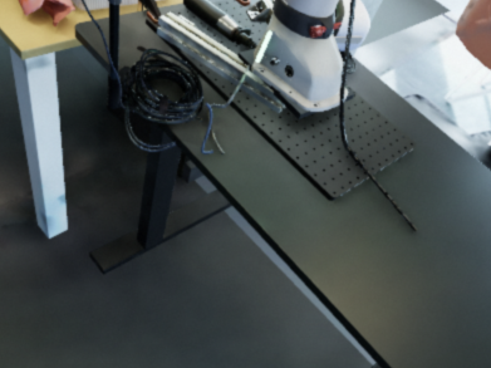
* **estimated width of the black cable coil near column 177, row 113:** 6.0 inches
